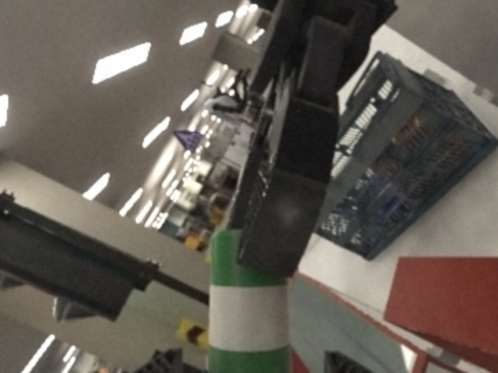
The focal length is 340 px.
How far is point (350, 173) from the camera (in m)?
0.529
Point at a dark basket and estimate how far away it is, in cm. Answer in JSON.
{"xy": [383, 125], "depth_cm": 47.9}
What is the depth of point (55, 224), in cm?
160.6
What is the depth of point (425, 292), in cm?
18.5
